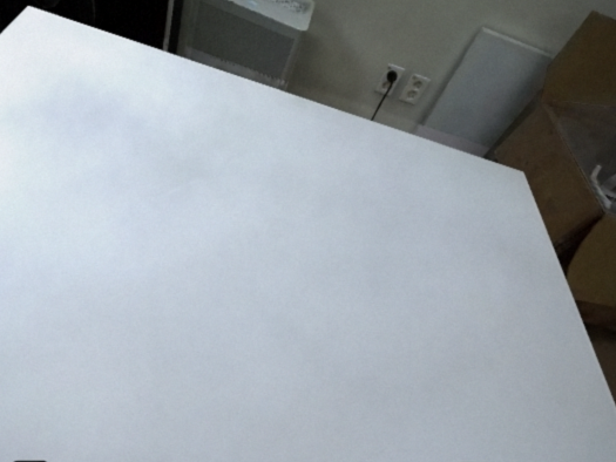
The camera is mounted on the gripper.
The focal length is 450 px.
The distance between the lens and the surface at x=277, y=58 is 1.44 m.
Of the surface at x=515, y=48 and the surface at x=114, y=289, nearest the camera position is the surface at x=114, y=289.
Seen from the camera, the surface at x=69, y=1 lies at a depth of 1.37 m.
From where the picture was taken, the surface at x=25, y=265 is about 0.38 m away.
